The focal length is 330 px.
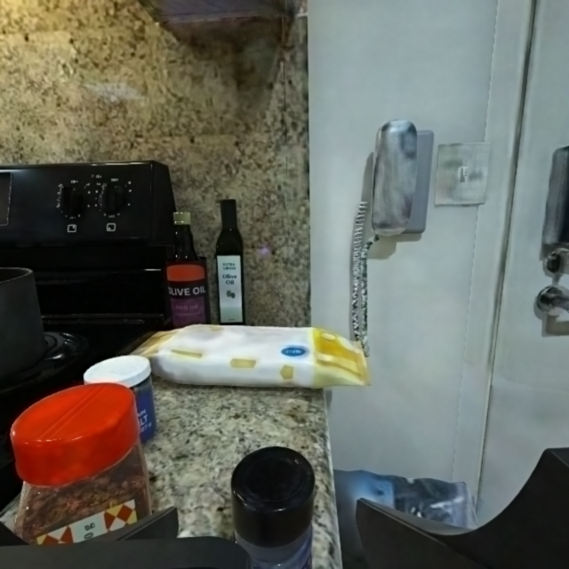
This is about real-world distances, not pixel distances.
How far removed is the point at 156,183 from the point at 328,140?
332 millimetres

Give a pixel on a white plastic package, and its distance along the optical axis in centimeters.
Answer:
[300,347], 47.7 centimeters

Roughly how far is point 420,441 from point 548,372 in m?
0.307

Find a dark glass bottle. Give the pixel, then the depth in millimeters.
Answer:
[231,303], 626 millimeters

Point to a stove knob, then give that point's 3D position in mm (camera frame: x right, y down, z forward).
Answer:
[68, 198], at (-371, -148, 568)

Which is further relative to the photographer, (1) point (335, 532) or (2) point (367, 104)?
(2) point (367, 104)

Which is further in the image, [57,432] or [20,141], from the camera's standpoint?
[20,141]

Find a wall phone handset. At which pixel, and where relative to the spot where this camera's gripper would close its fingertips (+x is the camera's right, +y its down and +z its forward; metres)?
[405,169], offset (0.217, -0.295, 0.432)

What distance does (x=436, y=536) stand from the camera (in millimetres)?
79

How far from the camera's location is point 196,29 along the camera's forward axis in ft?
1.954

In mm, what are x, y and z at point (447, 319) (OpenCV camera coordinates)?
(346, 74, 700)

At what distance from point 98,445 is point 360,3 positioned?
29.63 inches

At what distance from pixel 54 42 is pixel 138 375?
0.668m

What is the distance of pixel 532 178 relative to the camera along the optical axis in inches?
24.36

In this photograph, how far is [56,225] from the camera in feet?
1.910

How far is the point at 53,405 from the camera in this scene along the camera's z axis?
0.177 meters

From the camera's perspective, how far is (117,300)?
0.626m

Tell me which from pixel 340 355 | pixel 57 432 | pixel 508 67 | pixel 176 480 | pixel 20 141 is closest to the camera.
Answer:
pixel 57 432

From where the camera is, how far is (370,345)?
2.372 feet

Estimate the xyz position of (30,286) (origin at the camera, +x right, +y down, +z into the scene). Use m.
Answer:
(-0.314, 0.003, 0.409)

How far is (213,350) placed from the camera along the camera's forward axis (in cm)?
47.1
